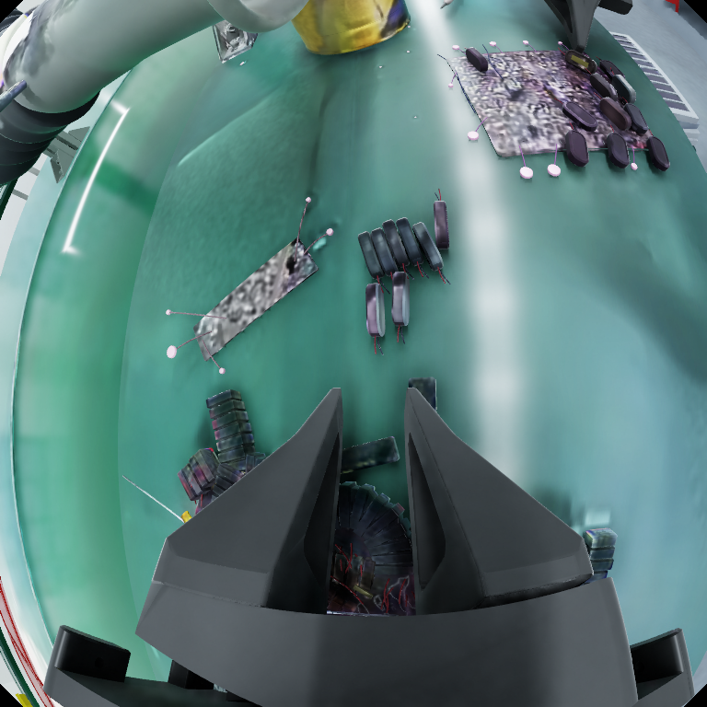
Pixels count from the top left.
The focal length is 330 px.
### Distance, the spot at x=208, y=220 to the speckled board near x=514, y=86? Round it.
0.20 metres.

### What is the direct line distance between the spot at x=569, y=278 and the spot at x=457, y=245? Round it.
0.05 metres.

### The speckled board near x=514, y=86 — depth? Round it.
0.13 metres.

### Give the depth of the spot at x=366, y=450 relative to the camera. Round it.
0.12 metres.

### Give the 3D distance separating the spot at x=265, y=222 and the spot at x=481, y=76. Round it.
0.15 metres.

